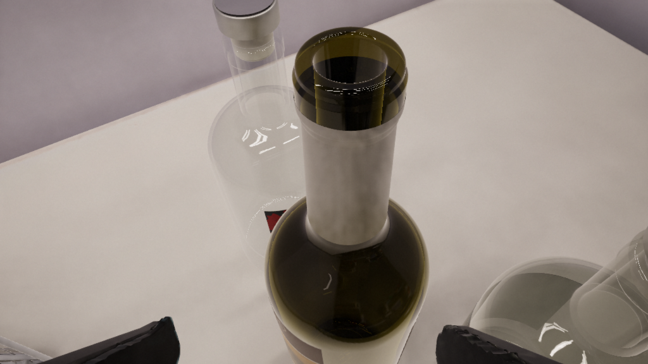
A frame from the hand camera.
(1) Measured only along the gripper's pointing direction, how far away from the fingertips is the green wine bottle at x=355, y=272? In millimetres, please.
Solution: Approx. 43 millimetres.
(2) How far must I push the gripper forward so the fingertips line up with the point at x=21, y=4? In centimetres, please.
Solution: Approx. 34.2 centimetres.
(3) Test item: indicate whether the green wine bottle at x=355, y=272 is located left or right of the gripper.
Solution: Right.
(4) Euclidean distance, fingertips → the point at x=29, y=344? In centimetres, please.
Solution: Approx. 36.1 centimetres.
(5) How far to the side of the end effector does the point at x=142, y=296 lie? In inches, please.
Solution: 6.2 inches left.
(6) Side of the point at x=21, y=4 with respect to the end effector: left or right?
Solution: Left.
